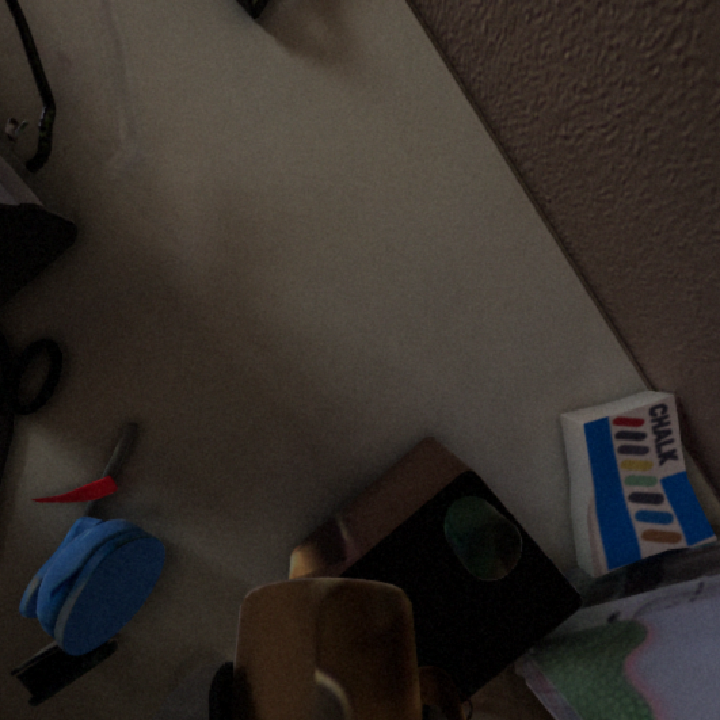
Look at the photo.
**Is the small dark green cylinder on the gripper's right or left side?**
Right

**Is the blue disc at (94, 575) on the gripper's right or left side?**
Left

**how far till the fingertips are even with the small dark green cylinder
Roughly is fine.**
0.05 meters

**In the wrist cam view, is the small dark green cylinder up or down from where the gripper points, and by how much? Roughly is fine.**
0.04 meters up

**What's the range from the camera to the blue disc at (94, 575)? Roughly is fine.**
0.25 meters

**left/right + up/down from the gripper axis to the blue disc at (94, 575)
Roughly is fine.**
0.15 meters left and 0.02 meters up

